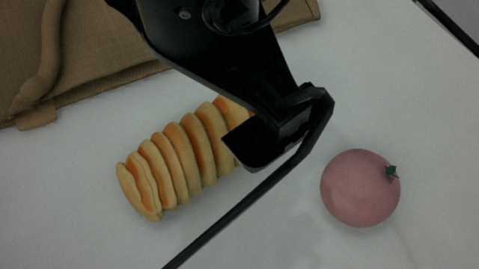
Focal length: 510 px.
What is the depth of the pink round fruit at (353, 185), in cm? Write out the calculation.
Actual size ~ 6.1 cm
Edges: (323, 170), (396, 206)
Size in the image = sqrt((396 - 323)**2 + (206 - 170)**2) = 81 px
Distance = focal length * actual size / size in the image = 510 * 6.1 / 81 = 38.4 cm
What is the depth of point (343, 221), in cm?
38.9
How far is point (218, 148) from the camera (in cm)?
39.5
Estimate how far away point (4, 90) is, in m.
0.44
